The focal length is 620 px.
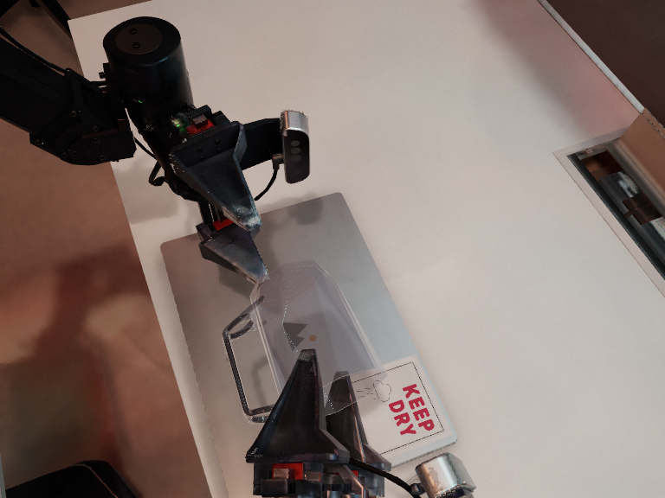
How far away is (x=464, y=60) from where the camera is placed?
0.915m

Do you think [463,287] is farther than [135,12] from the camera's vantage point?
No

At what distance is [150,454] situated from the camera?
133.7 centimetres

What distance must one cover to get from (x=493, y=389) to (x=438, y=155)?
32.2 centimetres

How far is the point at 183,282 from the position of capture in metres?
0.686

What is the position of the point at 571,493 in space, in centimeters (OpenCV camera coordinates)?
(23.4, 23.9, 60.1)

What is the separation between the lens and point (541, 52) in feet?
3.043

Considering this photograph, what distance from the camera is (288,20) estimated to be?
95.3 cm

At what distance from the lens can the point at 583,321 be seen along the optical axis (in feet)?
2.288

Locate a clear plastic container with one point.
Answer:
(318, 309)

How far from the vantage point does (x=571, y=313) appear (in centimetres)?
70.2

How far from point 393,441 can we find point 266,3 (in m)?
0.706

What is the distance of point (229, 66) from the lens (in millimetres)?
898

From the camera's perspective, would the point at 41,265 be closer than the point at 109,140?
No

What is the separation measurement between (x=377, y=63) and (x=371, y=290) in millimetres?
390

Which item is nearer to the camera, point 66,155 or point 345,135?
point 66,155

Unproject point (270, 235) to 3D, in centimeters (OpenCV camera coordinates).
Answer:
(-7.3, -1.6, 72.1)

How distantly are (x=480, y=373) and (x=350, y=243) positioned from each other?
0.676 ft
